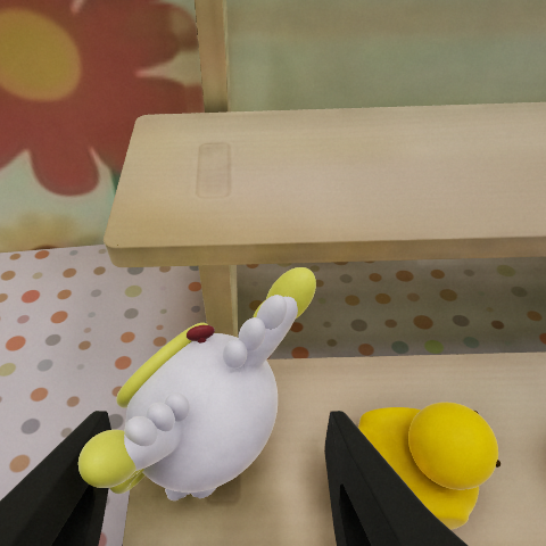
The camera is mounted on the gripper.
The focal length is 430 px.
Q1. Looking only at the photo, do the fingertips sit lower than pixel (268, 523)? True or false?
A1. False.

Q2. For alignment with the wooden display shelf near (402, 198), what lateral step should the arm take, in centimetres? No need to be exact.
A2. Best guess: 5 centimetres right.

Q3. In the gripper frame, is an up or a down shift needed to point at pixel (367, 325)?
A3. Move down.

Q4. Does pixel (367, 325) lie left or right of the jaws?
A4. The answer is right.

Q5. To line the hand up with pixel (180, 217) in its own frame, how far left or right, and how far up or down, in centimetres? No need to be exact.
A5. Go 1 centimetre left and 4 centimetres up.

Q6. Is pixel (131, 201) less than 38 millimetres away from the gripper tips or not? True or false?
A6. false

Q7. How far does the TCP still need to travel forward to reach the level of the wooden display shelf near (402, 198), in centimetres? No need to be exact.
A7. Estimated 5 centimetres.

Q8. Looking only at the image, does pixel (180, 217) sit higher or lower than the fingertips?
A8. In the image, pixel (180, 217) appears higher than the fingertips.

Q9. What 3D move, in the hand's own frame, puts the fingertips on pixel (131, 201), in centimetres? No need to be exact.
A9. It's 3 centimetres left, 4 centimetres up and 5 centimetres forward.

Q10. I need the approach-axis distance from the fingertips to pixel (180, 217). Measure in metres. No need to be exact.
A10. Around 0.04 metres forward.

